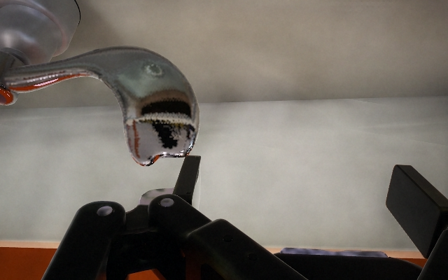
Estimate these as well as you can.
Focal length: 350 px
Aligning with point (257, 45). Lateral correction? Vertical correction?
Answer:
12 mm left / 50 mm up.
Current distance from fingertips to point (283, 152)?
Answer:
Roughly 58 mm.
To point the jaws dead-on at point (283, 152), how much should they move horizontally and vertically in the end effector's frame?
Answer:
6 mm right / 17 mm down.
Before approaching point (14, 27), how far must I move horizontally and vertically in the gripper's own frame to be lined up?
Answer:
129 mm left / 63 mm up.
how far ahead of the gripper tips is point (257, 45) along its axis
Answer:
Roughly 62 mm.
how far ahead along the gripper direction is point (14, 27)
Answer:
Roughly 15 mm.
